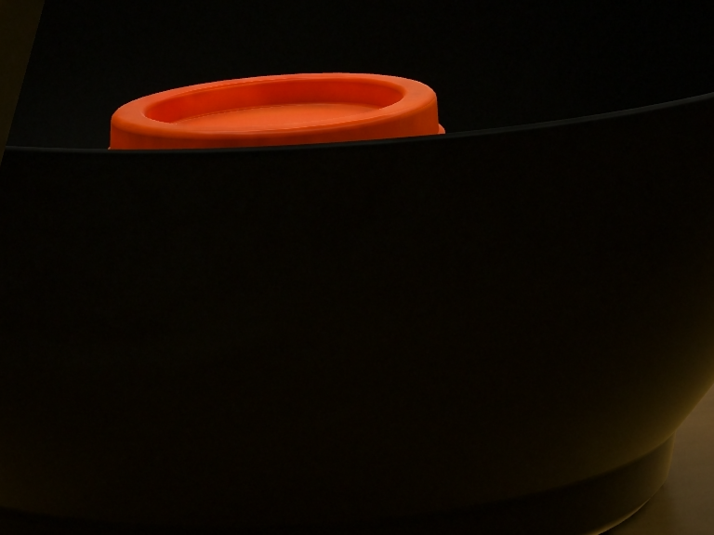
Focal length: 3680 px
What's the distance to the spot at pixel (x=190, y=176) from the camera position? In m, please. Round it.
0.47
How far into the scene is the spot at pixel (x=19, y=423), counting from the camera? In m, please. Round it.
0.50
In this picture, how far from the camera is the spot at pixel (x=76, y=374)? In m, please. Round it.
0.49
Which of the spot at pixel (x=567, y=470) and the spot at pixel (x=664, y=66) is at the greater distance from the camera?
spot at pixel (x=664, y=66)
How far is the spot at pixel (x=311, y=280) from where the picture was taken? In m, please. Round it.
0.48
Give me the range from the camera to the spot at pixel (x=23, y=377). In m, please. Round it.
0.50
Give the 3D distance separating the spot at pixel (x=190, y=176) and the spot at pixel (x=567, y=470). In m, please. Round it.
0.08
